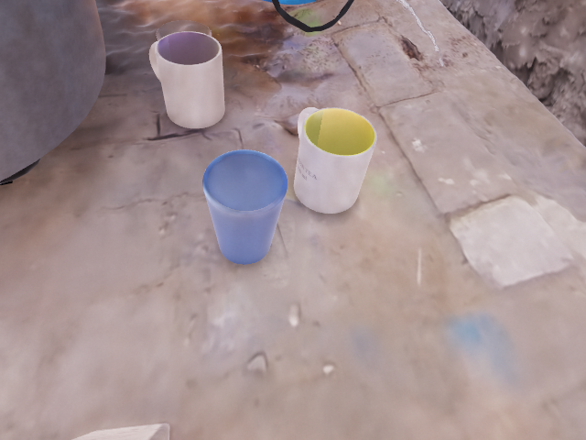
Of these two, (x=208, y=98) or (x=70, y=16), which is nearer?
(x=70, y=16)

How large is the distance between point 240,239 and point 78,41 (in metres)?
0.251

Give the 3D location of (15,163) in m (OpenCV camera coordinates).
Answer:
(-0.256, -0.052, 0.356)

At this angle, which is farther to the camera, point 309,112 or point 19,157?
point 309,112

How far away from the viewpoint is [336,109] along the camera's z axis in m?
0.443

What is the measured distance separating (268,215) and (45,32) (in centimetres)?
24.6

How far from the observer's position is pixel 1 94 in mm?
312

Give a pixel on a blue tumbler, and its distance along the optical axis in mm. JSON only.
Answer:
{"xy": [235, 192], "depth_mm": 338}

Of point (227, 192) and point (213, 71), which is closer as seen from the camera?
point (227, 192)

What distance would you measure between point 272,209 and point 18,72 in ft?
0.774

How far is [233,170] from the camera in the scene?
35.2 centimetres

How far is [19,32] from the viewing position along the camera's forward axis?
30.6 centimetres

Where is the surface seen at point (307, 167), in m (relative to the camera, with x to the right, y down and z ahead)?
(0.016, -0.058, 0.427)

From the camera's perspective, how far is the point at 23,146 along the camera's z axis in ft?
1.160

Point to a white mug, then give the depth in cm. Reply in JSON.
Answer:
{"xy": [195, 89], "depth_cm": 48.7}

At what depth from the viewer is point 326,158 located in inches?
15.73

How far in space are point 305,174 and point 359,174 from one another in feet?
0.198

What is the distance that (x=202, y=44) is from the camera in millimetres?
517

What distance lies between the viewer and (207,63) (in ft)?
1.538
